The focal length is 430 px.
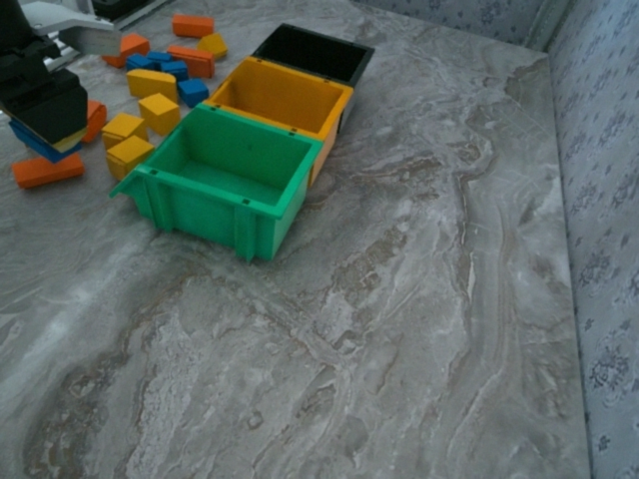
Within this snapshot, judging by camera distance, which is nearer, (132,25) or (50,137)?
(50,137)

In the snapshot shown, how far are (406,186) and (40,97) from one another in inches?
15.41

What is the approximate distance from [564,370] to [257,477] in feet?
0.951

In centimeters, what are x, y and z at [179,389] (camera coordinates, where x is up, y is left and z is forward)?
(-11.9, 11.1, 34.1)

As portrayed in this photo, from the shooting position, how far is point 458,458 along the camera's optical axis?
0.335m

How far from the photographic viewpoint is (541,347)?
1.350 feet

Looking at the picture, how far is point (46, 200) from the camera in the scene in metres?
0.450

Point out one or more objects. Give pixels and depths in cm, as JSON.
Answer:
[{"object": "black container", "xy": [288, 50], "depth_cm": 63.8}, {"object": "yellow container", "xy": [321, 106], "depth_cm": 54.7}, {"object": "green container", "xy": [206, 162], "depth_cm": 50.8}]

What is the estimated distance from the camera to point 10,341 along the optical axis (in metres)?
0.348

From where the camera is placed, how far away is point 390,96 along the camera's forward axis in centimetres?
68.1

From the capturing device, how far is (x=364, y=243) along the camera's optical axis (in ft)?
1.538

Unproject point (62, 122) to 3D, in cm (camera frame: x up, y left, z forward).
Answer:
(10.2, 22.5, 37.6)

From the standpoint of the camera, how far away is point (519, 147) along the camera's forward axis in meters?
0.634

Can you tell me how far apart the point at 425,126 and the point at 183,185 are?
39.8cm

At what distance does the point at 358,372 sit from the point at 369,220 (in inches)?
7.31

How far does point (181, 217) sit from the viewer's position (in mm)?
429

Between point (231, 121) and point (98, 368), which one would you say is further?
point (231, 121)
